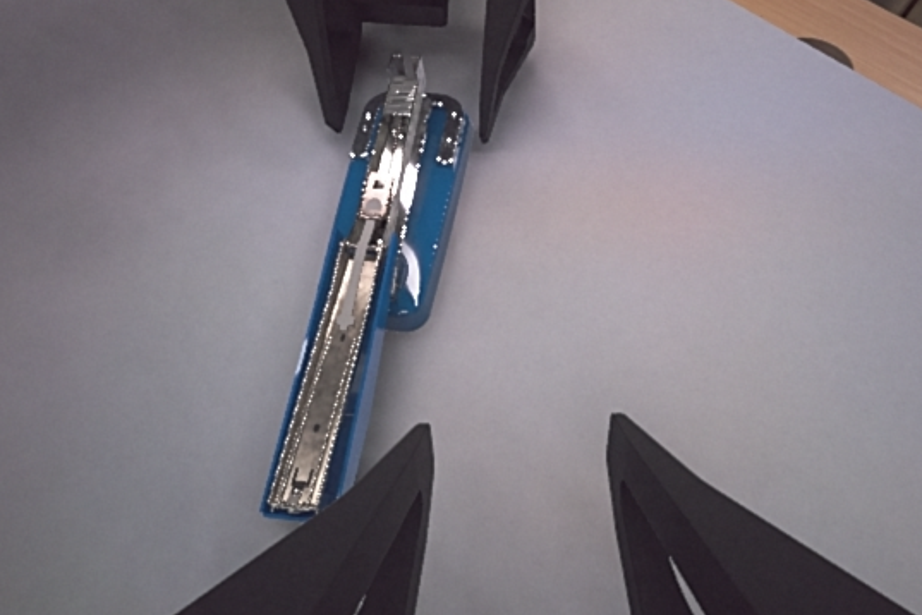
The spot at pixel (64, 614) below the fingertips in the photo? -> Yes
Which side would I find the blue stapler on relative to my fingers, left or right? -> Left
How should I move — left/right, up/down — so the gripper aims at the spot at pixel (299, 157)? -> Left: 11.8 cm and up: 3.0 cm
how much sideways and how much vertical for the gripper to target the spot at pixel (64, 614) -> Left: 16.4 cm and down: 9.7 cm
